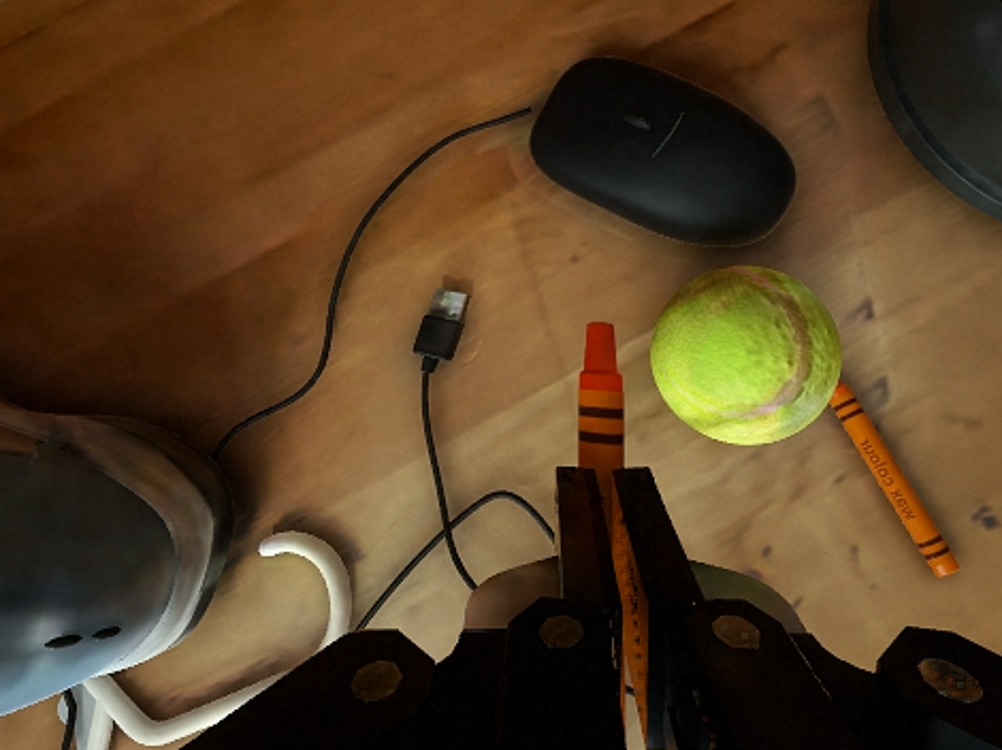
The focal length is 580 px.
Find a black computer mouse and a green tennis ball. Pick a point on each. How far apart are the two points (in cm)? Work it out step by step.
Black computer mouse: pixel (608, 148), depth ≈ 22.7 cm
Green tennis ball: pixel (725, 354), depth ≈ 18.0 cm
Difference across the image ≈ 8.4 cm
Depth difference = 22.7 - 18.0 = 4.7 cm
Distance = sqrt(difference across the image^2 + depth difference^2) = sqrt(8.4^2 + 4.7^2) = 9.6 cm
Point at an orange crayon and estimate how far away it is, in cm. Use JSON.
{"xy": [598, 380], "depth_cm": 10.4}
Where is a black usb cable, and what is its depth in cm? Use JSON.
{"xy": [438, 335], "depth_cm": 23.8}
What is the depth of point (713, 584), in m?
0.078
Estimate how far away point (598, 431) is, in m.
0.104
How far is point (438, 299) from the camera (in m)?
0.242
